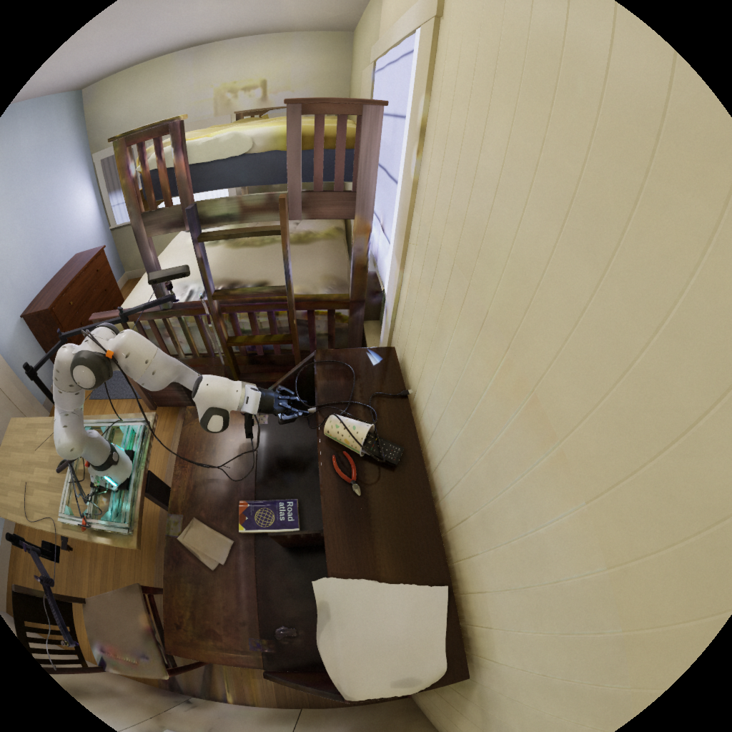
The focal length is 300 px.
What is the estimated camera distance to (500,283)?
0.43 meters

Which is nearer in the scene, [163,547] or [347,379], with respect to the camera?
[347,379]

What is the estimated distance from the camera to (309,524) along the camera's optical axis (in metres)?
0.85

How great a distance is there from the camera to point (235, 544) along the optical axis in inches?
30.68

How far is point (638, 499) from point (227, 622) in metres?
1.01

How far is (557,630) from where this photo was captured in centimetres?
24.2

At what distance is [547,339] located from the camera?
0.33 metres

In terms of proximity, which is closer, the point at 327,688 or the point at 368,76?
the point at 327,688

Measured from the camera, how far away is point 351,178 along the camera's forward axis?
3.493 ft

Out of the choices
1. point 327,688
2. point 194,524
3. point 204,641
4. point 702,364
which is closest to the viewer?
point 702,364

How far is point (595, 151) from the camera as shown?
0.19 m

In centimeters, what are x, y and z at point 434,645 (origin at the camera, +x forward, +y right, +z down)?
(44.8, 14.7, 60.2)

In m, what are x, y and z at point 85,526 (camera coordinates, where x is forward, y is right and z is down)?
(0.672, -1.041, 0.595)

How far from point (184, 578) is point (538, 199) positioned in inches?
48.83

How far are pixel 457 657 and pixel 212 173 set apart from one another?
67.29 inches

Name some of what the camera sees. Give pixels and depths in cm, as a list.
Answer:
- folded paper (209, 544): 76.2 cm
- cable (402, 393): 89.0 cm
- chair (131, 614): 71.0 cm
- white sheet (358, 617): 49.0 cm
- bedding (228, 139): 84.1 cm

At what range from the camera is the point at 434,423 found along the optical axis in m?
0.75

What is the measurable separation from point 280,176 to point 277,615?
1.52 meters
